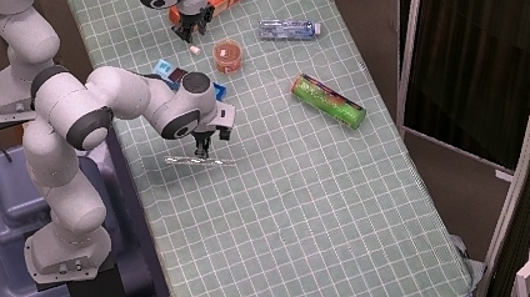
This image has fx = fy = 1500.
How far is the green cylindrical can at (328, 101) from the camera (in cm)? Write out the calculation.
Real size ≈ 21.0 cm
Endpoints: (295, 82), (362, 121)
Apparent size = sqrt((362 - 295)^2 + (121 - 82)^2) = 78 px
Distance = focal length * real size / apparent size = 1500 * 21.0 / 78 = 403.8 cm
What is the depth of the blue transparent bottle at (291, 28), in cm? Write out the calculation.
Real size ≈ 16.0 cm
Endpoints: (257, 28), (314, 28)
Apparent size = 314 - 257 = 57 px
Distance = focal length * real size / apparent size = 1500 * 16.0 / 57 = 421.1 cm
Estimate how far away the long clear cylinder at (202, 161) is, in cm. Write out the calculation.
Real size ≈ 19.3 cm
Endpoints: (163, 159), (236, 163)
Apparent size = sqrt((236 - 163)^2 + (163 - 159)^2) = 73 px
Distance = focal length * real size / apparent size = 1500 * 19.3 / 73 = 396.6 cm
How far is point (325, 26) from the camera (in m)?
4.232
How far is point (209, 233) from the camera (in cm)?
389.6
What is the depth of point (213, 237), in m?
3.891
